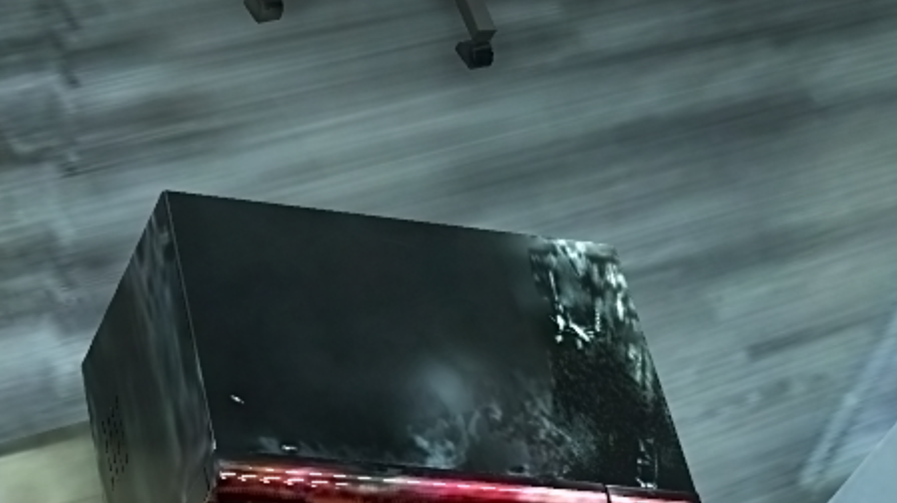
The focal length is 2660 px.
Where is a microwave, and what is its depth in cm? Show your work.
Pixel: (486, 374)
Endpoints: (90, 415), (684, 455)
Span in the image = sqrt((684 - 90)**2 + (455 - 415)**2) = 595 px
True span ~ 56.2 cm
Distance = focal length * true span / span in the image = 2660 * 56.2 / 595 = 251.2 cm
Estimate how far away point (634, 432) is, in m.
2.467
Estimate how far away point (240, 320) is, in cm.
237.6
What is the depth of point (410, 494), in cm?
232.0
